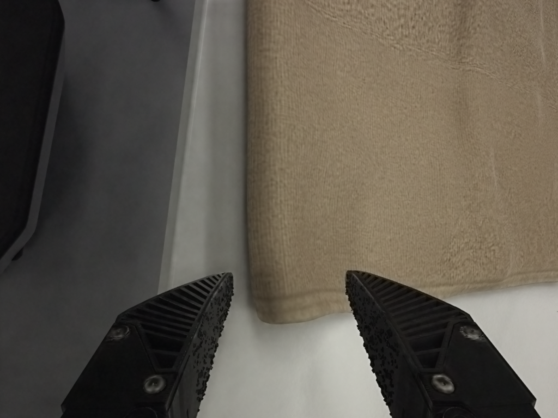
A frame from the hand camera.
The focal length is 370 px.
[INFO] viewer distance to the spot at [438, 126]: 27 cm
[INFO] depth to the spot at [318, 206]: 20 cm
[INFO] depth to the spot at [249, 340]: 19 cm
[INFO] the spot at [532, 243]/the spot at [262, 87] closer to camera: The spot at [262, 87]
